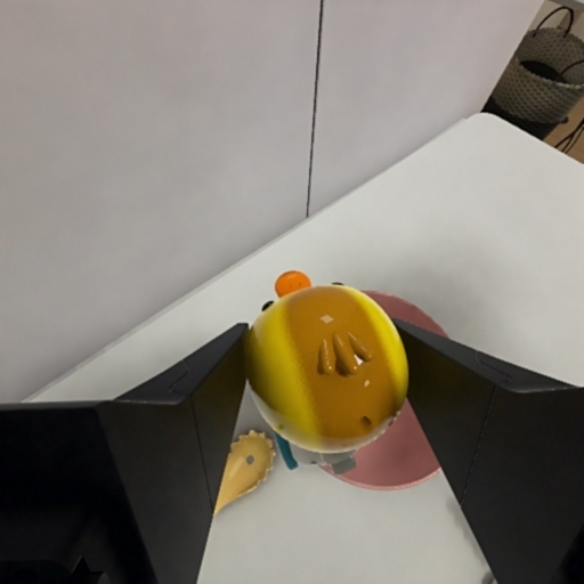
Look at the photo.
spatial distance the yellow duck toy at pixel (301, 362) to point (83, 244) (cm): 21.5
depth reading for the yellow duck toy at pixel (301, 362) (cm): 6.9
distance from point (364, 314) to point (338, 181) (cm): 32.9
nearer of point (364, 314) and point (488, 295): point (364, 314)
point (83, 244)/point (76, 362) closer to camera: point (83, 244)
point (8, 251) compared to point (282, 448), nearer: point (282, 448)
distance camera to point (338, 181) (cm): 36.5
